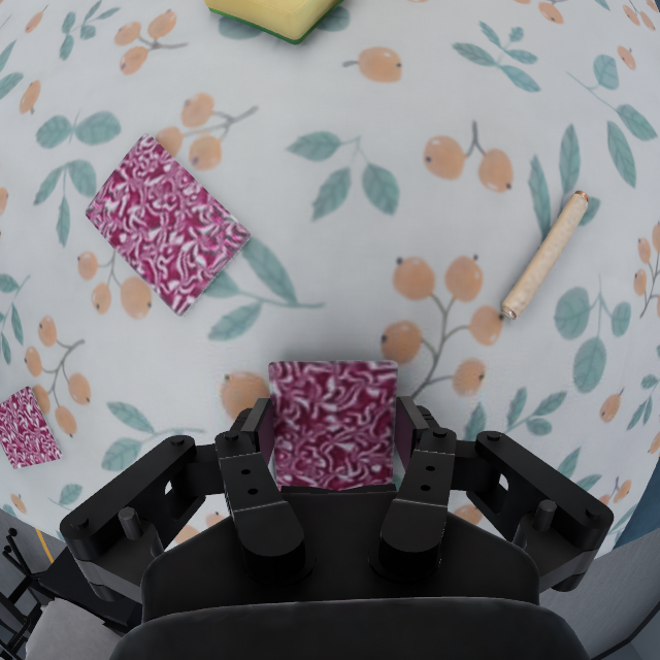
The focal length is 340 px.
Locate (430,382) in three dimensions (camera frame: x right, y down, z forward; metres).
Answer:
(0.052, 0.027, 0.167)

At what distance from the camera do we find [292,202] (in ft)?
0.49

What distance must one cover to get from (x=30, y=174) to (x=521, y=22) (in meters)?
0.34

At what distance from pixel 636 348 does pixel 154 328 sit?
305 millimetres

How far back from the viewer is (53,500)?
18.7 centimetres

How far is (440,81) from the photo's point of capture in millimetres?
138

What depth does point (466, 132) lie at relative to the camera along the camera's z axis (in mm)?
143

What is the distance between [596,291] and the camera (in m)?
0.16

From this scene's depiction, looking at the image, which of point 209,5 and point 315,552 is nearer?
point 315,552

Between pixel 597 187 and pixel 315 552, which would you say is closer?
pixel 315 552

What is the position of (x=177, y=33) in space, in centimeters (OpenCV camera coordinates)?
(-9.0, -17.5, 12.9)

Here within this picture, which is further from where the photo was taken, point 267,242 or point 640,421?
point 640,421

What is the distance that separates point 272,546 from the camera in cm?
5.1

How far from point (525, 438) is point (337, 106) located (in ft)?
0.70

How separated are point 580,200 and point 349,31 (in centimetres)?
15.5

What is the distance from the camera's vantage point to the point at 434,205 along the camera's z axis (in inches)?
5.93

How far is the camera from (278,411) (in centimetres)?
14.7
